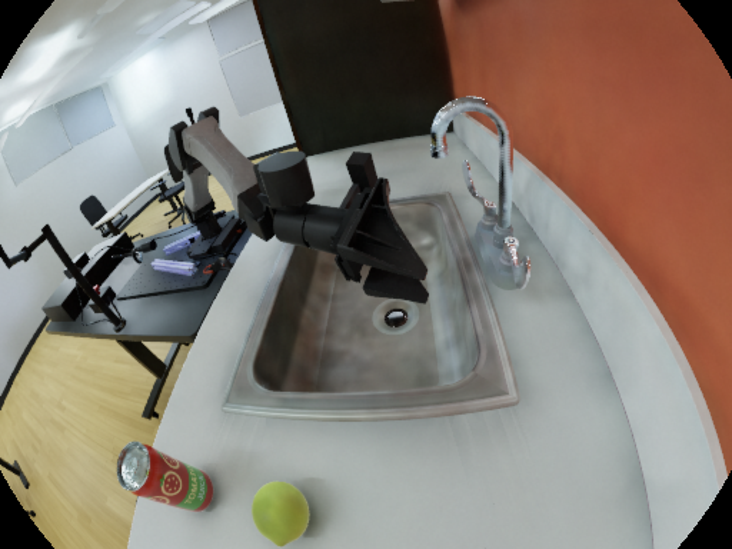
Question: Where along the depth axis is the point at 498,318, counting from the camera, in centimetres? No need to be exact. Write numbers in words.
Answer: thirty-four centimetres

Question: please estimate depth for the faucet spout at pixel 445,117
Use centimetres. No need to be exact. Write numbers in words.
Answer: twenty-nine centimetres

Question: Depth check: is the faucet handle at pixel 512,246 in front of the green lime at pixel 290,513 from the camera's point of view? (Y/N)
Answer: N

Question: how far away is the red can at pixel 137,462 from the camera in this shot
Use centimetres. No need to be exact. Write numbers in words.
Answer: sixteen centimetres

